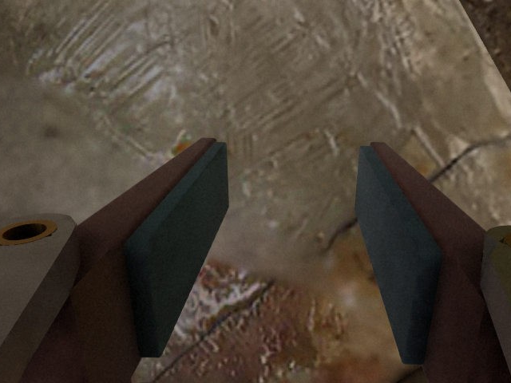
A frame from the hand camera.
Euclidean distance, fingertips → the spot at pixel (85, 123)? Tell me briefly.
191mm away.

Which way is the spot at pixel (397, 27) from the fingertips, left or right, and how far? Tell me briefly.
My estimate is 61mm right.

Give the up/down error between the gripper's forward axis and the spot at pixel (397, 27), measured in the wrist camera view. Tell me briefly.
Moving 45mm up aligns it.

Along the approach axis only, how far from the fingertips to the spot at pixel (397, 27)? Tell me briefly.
157mm or so.

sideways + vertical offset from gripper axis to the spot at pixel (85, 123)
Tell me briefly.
It's 132mm left and 11mm down in the gripper's frame.

